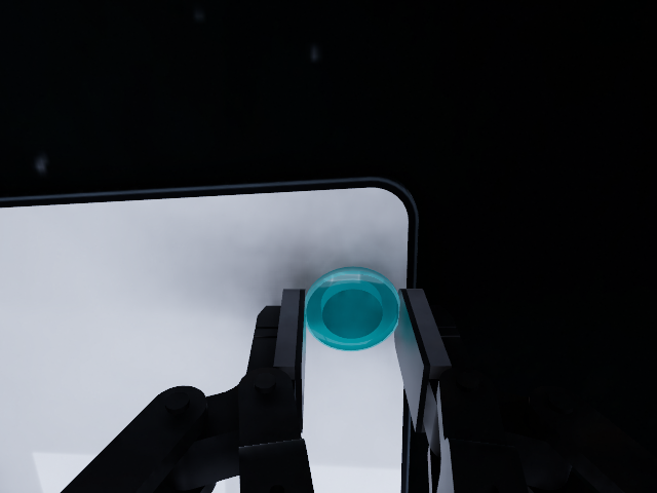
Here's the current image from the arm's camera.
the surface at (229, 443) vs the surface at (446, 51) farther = the surface at (446, 51)
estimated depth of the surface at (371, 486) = 204 mm
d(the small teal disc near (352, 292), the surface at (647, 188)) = 94 mm
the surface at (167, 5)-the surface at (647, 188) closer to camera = the surface at (167, 5)
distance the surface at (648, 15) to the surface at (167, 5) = 122 mm
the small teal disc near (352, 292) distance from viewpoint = 145 mm
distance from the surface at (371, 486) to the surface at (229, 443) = 120 mm
